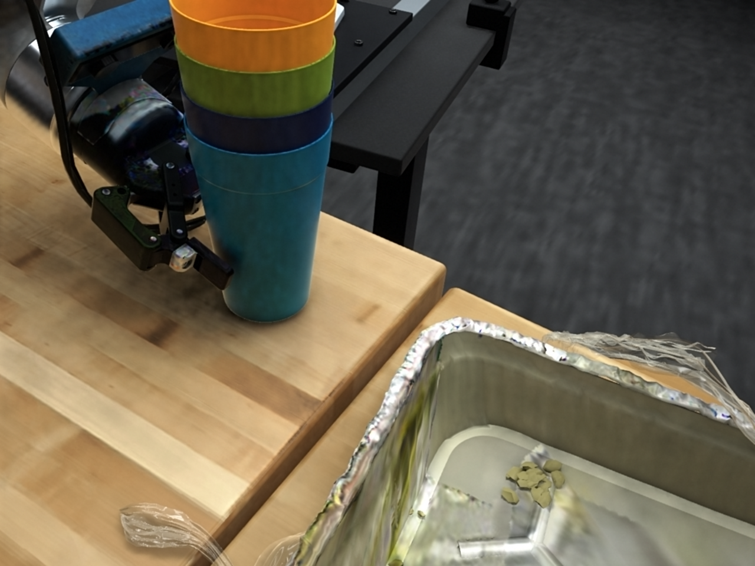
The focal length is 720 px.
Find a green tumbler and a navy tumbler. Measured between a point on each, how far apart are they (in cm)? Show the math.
Green tumbler: pixel (232, 91), depth ~ 40.4 cm
Navy tumbler: pixel (299, 126), depth ~ 42.9 cm
Gap in the image plane ~ 3.8 cm
Depth gap = 42.9 - 40.4 = 2.5 cm
Distance = sqrt(gap in the image plane**2 + depth gap**2) = sqrt(3.8**2 + 2.5**2) = 4.5 cm
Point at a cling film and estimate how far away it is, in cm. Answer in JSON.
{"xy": [693, 364], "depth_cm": 41.4}
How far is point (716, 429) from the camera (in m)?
0.434
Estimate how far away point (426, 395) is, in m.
0.444
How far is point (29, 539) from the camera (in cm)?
40.3
